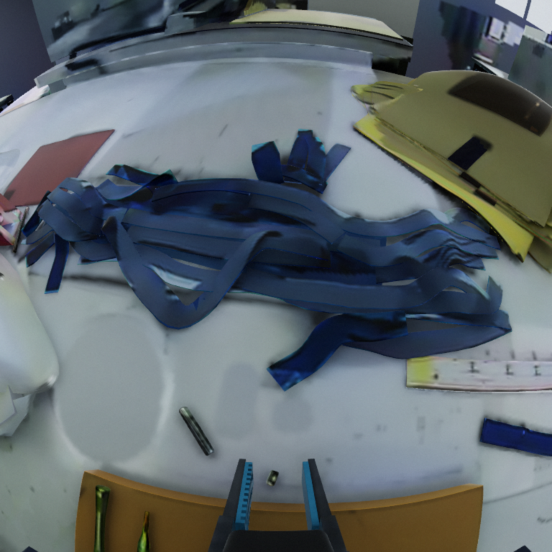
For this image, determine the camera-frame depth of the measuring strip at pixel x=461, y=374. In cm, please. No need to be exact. The camera is 18 cm from the measuring strip at pixel x=461, y=374.
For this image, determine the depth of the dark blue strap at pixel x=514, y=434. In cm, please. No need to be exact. The camera is 14 cm from the dark blue strap at pixel x=514, y=434.
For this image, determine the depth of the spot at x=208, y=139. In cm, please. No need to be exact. The camera is 35 cm from the spot at x=208, y=139.
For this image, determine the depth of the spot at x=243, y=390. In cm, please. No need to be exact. The camera is 18 cm from the spot at x=243, y=390.
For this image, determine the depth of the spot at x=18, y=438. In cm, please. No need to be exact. The camera is 14 cm from the spot at x=18, y=438.
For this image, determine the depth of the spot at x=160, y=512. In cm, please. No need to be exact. The camera is 12 cm from the spot at x=160, y=512.
